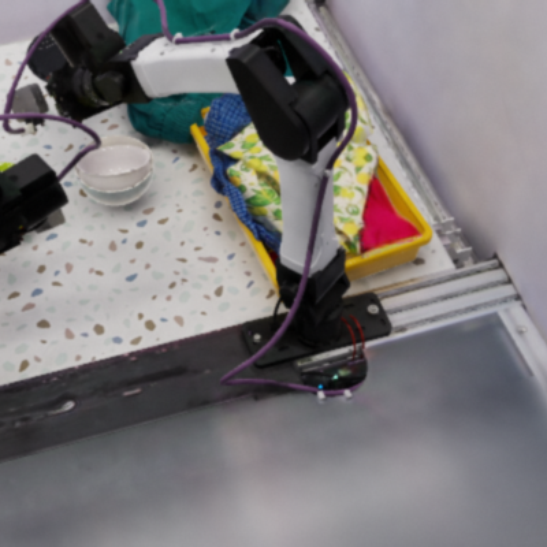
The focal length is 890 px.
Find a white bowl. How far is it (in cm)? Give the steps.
Position in the image: (111, 175)
Endpoints: (76, 168), (148, 168)
Apparent size = 148 - 76 = 72 px
Real size ≈ 10.7 cm
Depth = focal length × real size / apparent size = 890 × 10.7 / 72 = 132.3 cm
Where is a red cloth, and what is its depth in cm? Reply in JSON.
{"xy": [390, 226], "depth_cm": 124.1}
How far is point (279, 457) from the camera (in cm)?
111.0
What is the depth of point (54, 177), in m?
1.007
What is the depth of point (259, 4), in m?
1.543
